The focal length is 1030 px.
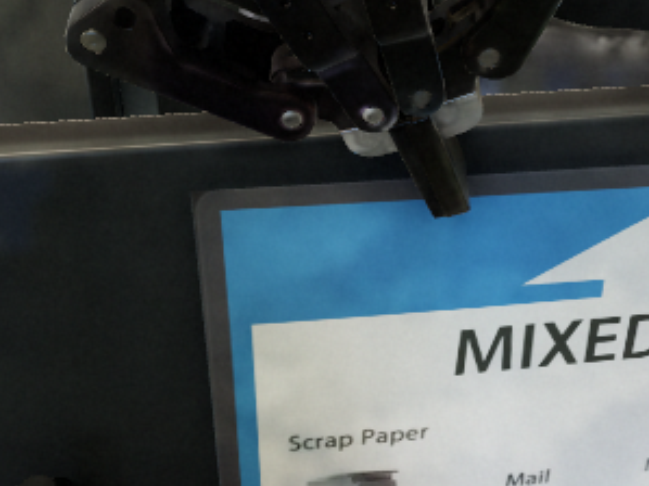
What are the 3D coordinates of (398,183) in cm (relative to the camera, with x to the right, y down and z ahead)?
(2.1, -1.6, 28.8)

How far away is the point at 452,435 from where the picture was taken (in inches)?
13.40

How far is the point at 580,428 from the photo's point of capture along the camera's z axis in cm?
34.7

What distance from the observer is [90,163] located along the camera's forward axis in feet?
0.913

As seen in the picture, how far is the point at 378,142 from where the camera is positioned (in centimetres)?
25.9

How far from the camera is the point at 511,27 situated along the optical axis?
8.89 inches

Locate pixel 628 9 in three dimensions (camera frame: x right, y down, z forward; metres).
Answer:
(0.223, -0.170, 0.763)

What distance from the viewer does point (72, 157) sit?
27.7 centimetres

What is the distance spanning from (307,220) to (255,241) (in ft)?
0.053

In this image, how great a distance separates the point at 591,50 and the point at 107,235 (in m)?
0.236

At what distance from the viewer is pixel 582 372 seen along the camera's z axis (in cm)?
33.4

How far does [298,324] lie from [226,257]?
3.2cm

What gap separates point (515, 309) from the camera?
316 mm

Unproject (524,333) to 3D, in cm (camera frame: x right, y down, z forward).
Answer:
(6.3, 2.8, 32.2)

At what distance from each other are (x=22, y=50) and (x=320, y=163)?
0.251m

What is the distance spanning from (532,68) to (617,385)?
0.162m

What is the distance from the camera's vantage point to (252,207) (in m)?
0.287

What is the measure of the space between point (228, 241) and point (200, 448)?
0.266 feet
